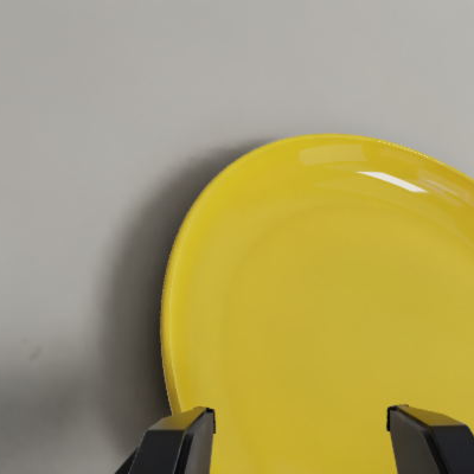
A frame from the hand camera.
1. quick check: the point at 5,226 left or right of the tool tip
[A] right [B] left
B
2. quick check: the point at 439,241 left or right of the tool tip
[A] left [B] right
B
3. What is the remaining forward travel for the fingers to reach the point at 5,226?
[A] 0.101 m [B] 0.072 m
B
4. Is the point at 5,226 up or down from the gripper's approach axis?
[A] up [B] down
A
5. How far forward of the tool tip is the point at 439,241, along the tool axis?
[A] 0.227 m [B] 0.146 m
B
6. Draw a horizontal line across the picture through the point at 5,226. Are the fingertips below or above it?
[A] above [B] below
B
